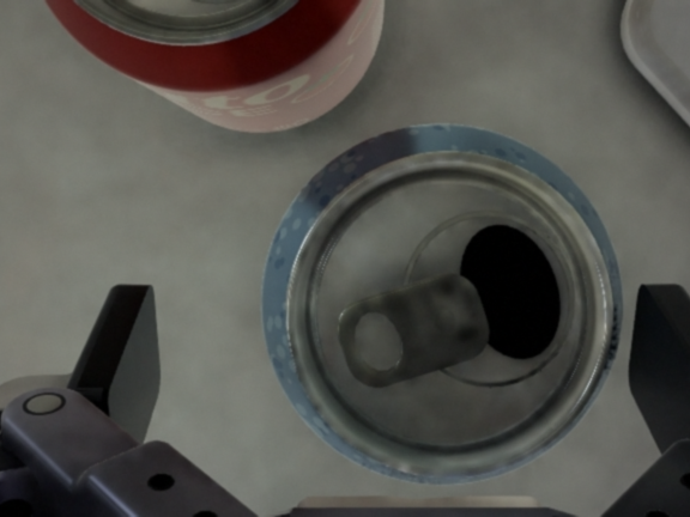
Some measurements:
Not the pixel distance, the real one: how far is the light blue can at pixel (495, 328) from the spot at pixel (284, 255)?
about 38 mm

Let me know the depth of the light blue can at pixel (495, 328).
about 178 mm

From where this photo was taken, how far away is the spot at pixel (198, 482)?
about 123 mm

